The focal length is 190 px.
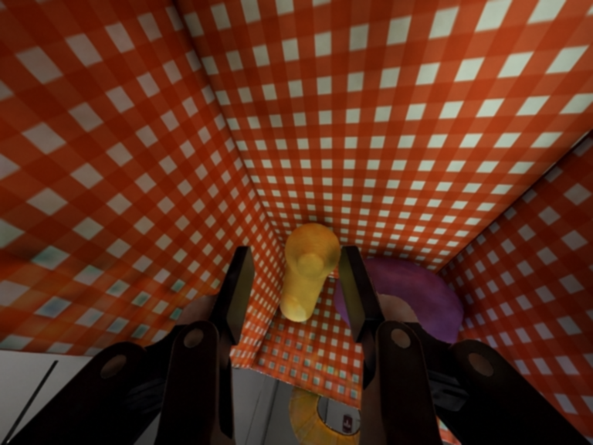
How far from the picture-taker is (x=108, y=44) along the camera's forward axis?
50mm

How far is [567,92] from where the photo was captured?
0.053m

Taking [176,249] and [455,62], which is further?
[176,249]

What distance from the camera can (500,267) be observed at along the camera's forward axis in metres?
0.091

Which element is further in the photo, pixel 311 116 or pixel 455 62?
pixel 311 116

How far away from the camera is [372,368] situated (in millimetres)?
63

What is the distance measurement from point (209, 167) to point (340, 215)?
79mm

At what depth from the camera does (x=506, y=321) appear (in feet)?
0.297

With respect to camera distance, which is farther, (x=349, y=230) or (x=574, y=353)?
(x=349, y=230)

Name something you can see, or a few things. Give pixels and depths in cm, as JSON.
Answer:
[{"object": "toy banana", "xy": [306, 252], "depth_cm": 8.0}]

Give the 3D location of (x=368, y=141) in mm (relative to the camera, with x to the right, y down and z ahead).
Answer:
(30, -34, 78)

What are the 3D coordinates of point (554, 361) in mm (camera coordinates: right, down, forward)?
(99, 53, 72)

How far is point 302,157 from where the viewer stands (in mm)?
93

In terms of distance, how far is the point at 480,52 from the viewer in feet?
0.168

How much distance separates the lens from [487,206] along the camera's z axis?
0.286ft

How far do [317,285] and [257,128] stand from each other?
0.114m

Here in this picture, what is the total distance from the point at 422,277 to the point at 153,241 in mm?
139

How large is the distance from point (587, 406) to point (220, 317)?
0.128m
